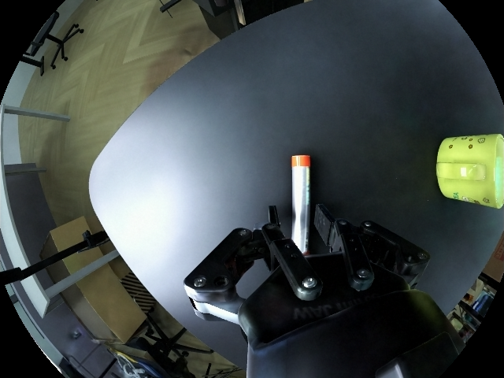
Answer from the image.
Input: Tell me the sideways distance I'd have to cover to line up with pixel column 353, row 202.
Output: 6.4 centimeters to the right
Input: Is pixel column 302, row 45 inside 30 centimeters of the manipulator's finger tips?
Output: Yes
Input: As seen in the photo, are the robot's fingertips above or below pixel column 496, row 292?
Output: Above
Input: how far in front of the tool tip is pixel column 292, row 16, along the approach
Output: 5.0 centimeters
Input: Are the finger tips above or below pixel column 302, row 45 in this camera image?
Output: Below
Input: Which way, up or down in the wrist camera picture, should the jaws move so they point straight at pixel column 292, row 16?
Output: Up
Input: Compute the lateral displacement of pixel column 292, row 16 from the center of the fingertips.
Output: 0.6 centimeters to the right
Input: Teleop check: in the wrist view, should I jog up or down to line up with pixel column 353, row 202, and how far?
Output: 0.8 centimeters up
